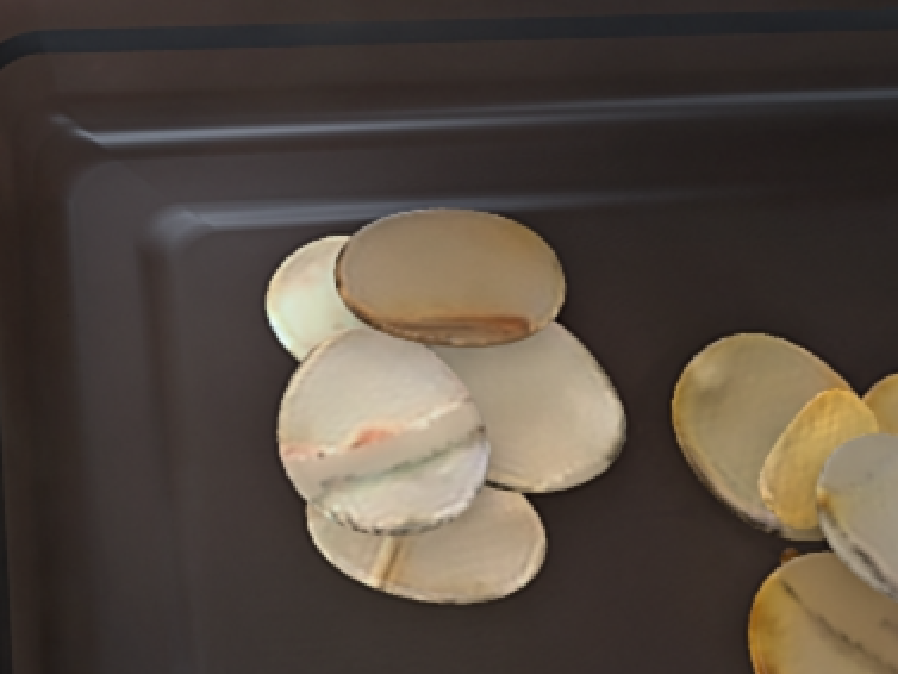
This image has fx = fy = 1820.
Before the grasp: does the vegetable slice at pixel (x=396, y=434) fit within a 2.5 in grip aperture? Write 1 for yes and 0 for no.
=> 1
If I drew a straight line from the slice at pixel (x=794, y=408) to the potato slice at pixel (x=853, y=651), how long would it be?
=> Around 2.2 in
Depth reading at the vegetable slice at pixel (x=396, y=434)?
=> Around 14.6 in
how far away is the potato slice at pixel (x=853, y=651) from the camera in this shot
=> Around 14.6 in
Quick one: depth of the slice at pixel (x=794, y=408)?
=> Around 15.3 in
